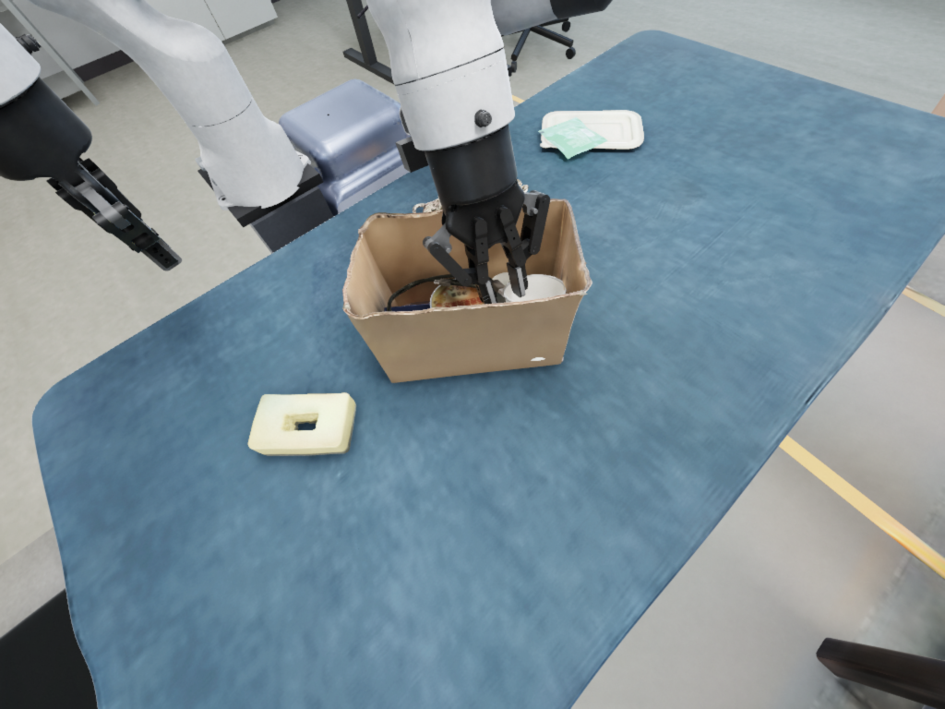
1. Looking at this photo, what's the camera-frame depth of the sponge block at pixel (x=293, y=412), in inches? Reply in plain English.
Somewhere near 17.9 inches.
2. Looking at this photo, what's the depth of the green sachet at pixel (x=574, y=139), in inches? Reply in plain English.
Somewhere near 27.5 inches.
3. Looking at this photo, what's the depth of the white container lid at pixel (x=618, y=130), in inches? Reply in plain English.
Somewhere near 28.3 inches.
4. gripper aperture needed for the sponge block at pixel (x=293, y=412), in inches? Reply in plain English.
Approximately 2.9 inches.
